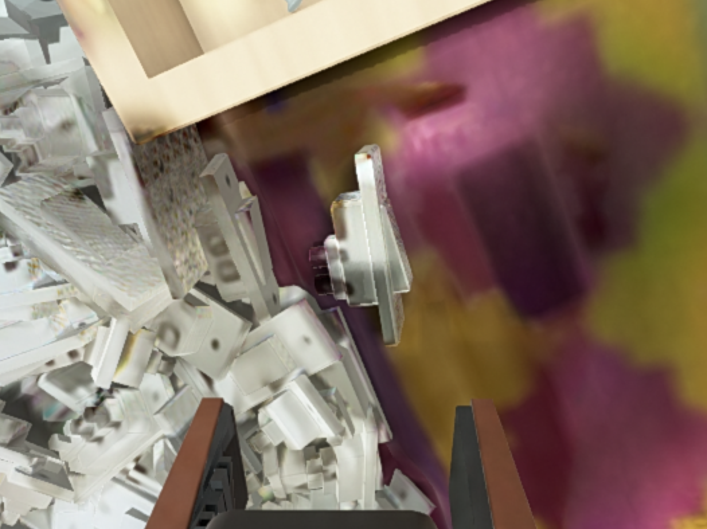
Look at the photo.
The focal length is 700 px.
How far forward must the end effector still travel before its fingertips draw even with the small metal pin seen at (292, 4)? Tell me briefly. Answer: Close to 0.090 m.
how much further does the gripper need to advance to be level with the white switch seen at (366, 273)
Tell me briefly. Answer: 0.069 m more.
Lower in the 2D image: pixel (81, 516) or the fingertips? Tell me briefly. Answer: Pixel (81, 516) is lower in the 2D image.
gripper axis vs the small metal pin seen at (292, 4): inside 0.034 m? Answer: no
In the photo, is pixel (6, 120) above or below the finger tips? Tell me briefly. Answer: In the photo, pixel (6, 120) is above the finger tips.
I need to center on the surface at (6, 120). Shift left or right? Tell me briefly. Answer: Left!
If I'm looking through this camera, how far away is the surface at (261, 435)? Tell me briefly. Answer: Roughly 0.246 m.
